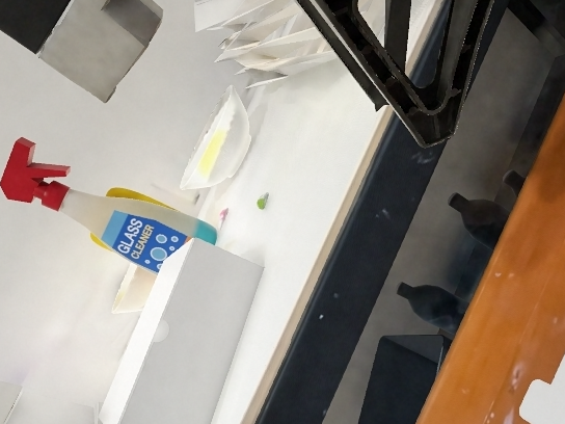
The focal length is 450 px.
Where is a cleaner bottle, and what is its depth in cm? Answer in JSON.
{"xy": [137, 226], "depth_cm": 56.0}
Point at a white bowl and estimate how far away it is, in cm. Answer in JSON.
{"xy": [225, 149], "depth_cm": 63.3}
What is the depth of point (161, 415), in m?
0.339
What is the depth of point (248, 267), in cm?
39.1
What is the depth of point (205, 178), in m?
0.651
